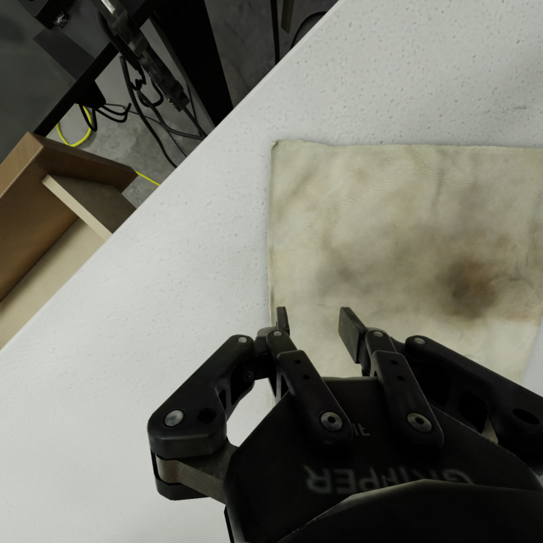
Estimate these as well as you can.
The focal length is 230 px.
**Question:** up or down in the picture so the gripper points at point 9,219
**Answer:** Shift up, then it points at point 9,219.

**Question:** From the tips of the fingers, how far is it to point 73,21? Measure in cm.
**Answer:** Estimated at 35.0 centimeters.

**Question:** How much further along its pointing direction must the tool tip go to reach the level of point 9,219? Measure in cm.
**Answer:** Looks like 10.5 centimeters.

**Question:** How big is the sideways gap from the hand to point 56,169, and which way? Measure in cm.
**Answer:** 26.4 centimeters to the left, approximately.

**Question:** Tell me the distance from the viewpoint to point 56,169. Measure in cm.
**Answer:** Its depth is about 24.7 centimeters.

